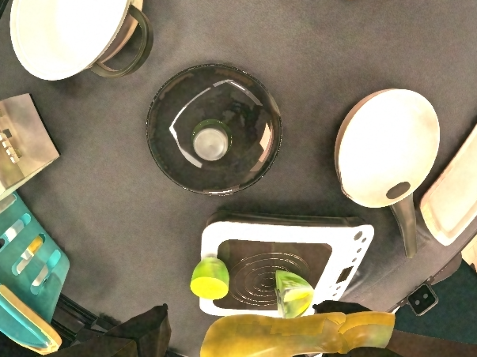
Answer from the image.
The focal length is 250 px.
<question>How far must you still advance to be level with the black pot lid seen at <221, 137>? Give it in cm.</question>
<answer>About 10.2 centimeters</answer>
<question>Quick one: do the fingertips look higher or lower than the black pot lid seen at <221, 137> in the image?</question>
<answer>Lower</answer>
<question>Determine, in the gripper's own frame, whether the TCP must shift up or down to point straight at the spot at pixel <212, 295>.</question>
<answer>Down</answer>
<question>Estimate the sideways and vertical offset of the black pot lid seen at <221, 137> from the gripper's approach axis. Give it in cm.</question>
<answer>1.3 centimeters left, then 6.8 centimeters up</answer>
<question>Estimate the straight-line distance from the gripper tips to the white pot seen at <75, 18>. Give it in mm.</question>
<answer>About 252 millimeters</answer>
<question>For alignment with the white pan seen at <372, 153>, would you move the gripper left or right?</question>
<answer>Right</answer>
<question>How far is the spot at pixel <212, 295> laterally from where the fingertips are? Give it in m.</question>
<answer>0.024 meters left</answer>
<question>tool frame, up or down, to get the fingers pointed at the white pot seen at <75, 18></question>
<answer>Up</answer>
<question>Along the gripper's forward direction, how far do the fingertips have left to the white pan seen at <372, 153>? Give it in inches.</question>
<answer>About 5.5 inches</answer>
